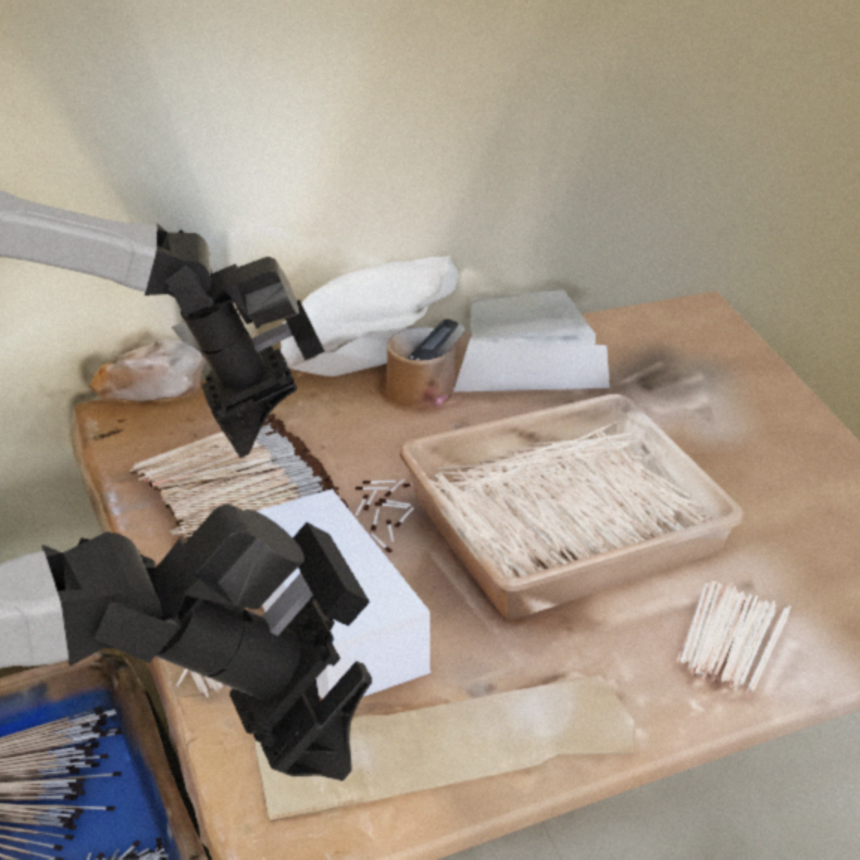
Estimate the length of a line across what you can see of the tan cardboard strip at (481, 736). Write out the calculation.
Real size ≈ 37.1 cm
Edge pixels: (261, 778), (625, 709)
Size in pixels = sqrt((625 - 261)^2 + (778 - 709)^2) = 370 px
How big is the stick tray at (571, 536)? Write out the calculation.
Real size ≈ 32.4 cm
Edge pixels: (443, 535), (688, 455)
Size in pixels = sqrt((688 - 443)^2 + (535 - 455)^2) = 258 px
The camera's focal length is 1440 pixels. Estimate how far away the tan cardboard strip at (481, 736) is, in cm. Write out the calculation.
Distance from the camera = focal length * real size / size in pixels = 1440 * 37.1 / 370 = 144.4 cm
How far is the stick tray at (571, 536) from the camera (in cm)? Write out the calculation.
Distance from the camera = focal length * real size / size in pixels = 1440 * 32.4 / 258 = 180.8 cm
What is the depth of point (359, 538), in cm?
156.3
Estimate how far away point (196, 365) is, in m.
1.937
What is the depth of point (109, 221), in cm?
156.5
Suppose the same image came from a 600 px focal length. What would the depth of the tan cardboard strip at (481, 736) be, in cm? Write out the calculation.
Distance from the camera = focal length * real size / size in pixels = 600 * 37.1 / 370 = 60.2 cm
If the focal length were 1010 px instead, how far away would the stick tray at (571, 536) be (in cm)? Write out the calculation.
Distance from the camera = focal length * real size / size in pixels = 1010 * 32.4 / 258 = 126.8 cm
